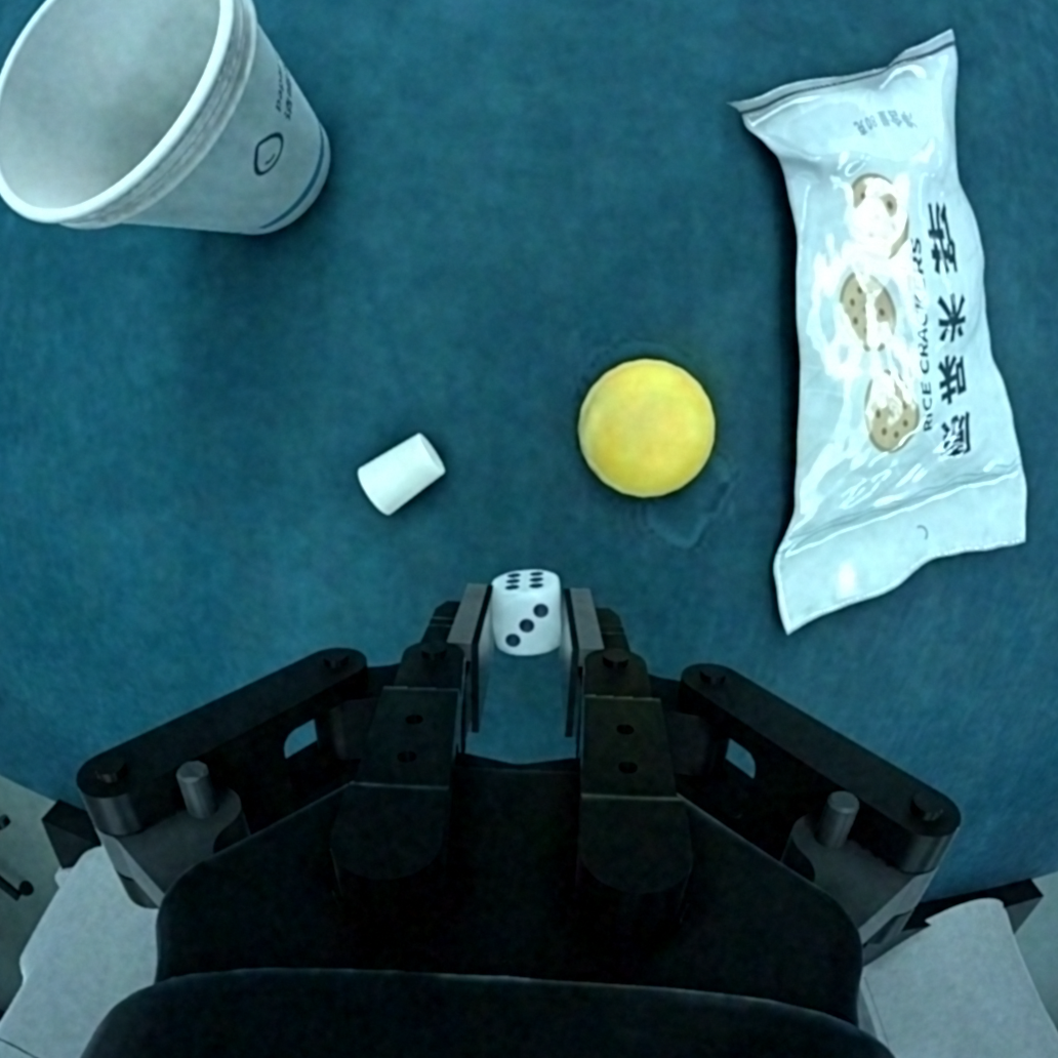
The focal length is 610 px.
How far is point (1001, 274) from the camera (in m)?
0.186
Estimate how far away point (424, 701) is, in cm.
8.9
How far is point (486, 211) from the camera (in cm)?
18.7
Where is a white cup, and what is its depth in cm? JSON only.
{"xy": [175, 126], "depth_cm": 8.8}
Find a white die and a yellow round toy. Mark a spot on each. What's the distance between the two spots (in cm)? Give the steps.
White die: at (533, 602), depth: about 14.7 cm
Yellow round toy: at (648, 428), depth: about 18.7 cm
Gap in the image plane: about 6.1 cm
Depth gap = 18.7 - 14.7 = 4.0 cm
Distance = sqrt(gap in the image plane^2 + depth gap^2) = sqrt(6.1^2 + 4.0^2) = 7.3 cm
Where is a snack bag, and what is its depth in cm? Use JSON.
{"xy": [873, 341], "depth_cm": 17.1}
